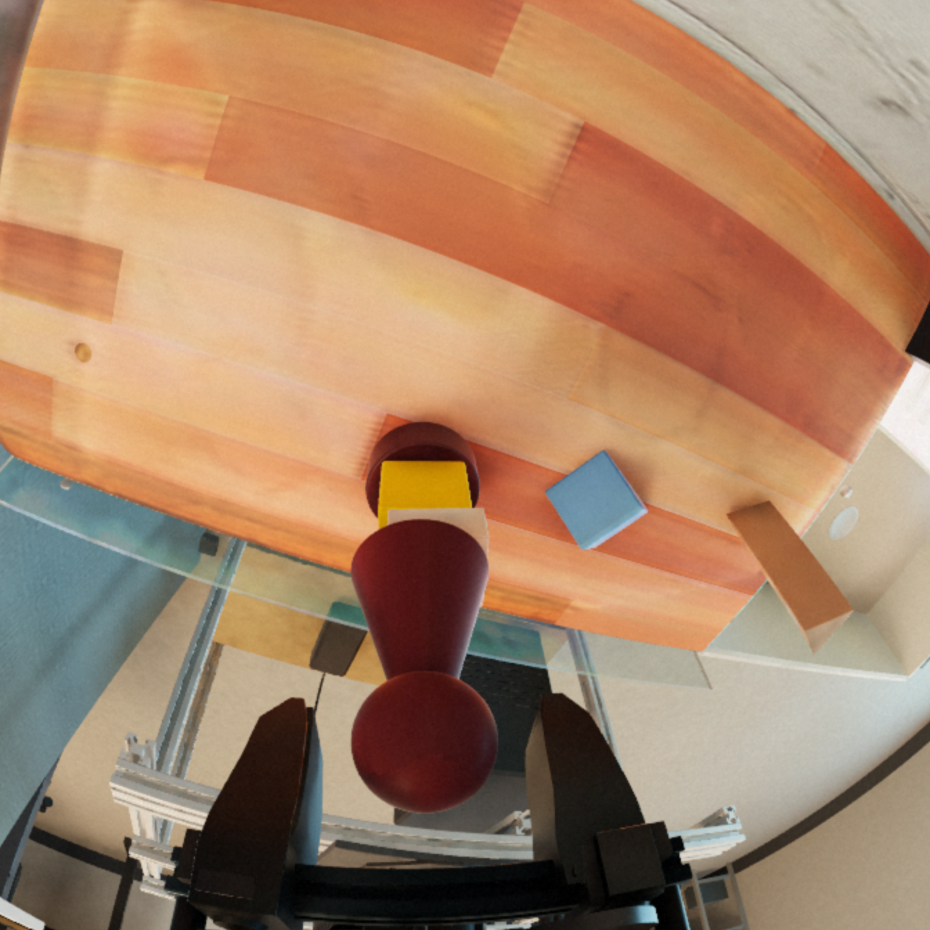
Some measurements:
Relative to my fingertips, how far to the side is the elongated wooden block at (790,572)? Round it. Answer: 0.15 metres to the right or so.
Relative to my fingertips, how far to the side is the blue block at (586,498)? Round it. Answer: 0.07 metres to the right or so.
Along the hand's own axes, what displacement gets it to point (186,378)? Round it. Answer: Go 0.09 metres to the left, 0.04 metres up and 0.11 metres forward.
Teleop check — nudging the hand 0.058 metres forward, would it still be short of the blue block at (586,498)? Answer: yes
